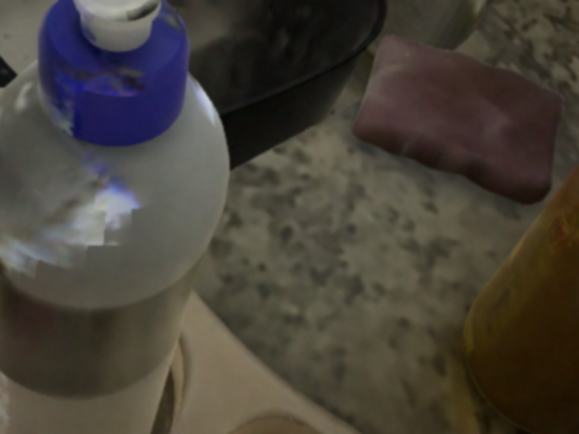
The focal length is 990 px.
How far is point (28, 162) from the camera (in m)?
0.190
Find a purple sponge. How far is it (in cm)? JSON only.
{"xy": [459, 136], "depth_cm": 44.8}
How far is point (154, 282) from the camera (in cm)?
20.7
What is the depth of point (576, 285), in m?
0.316
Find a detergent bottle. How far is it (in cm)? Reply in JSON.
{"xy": [84, 217], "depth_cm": 19.0}
